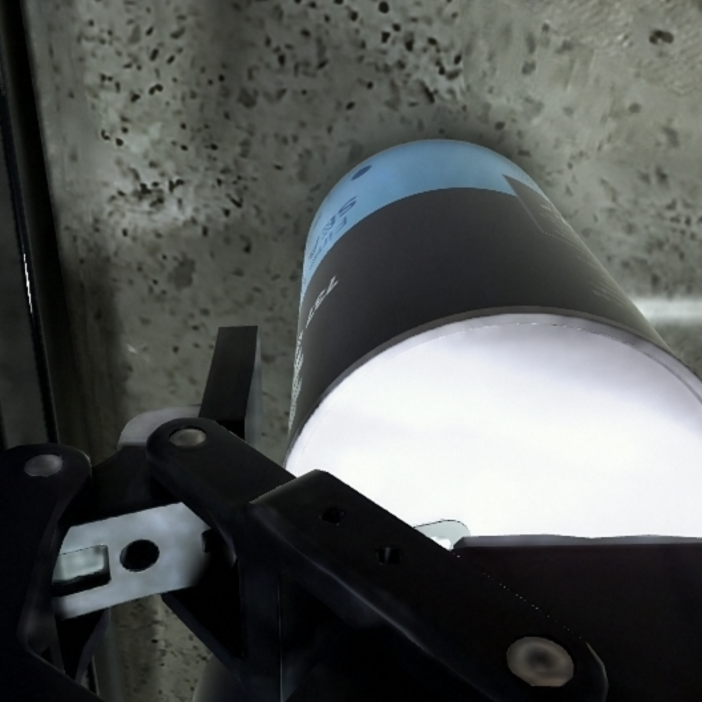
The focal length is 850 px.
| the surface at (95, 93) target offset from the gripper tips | Left 10.2cm, up 2.9cm, forward 11.3cm |
